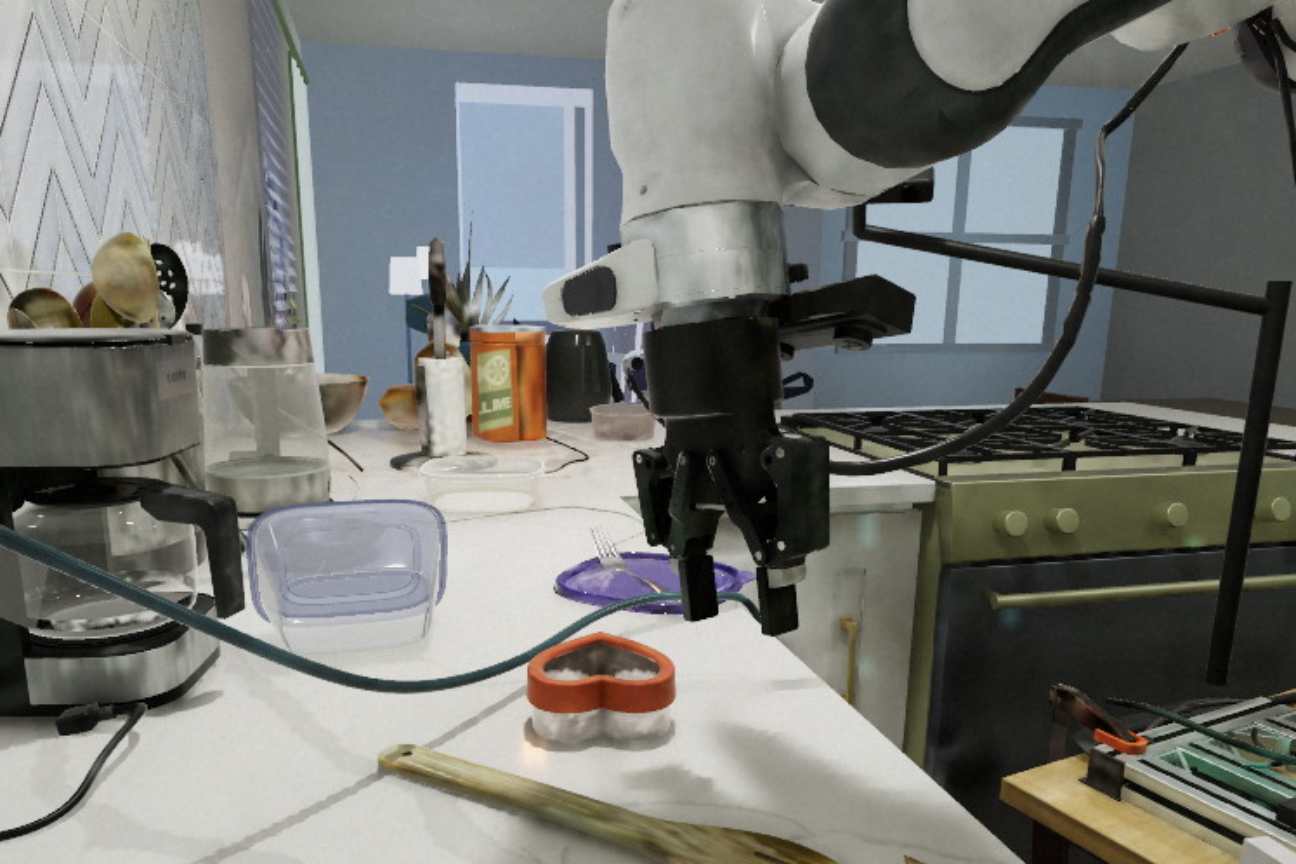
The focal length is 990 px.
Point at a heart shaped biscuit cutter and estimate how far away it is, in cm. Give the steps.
Pixel: (578, 703)
Opposite edges: (526, 686), (676, 686)
Span in the image = 676 - 526 = 150 px
True span ≈ 9.8 cm
Depth = focal length * true span / span in the image = 990 * 9.8 / 150 = 64.7 cm
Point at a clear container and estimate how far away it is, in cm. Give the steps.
Pixel: (332, 556)
Opposite edges: (255, 578), (442, 578)
Span in the image = 442 - 255 = 187 px
True span ≈ 14.8 cm
Depth = focal length * true span / span in the image = 990 * 14.8 / 187 = 78.4 cm
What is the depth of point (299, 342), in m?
1.184
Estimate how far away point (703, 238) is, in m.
0.491
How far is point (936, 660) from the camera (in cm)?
156.7
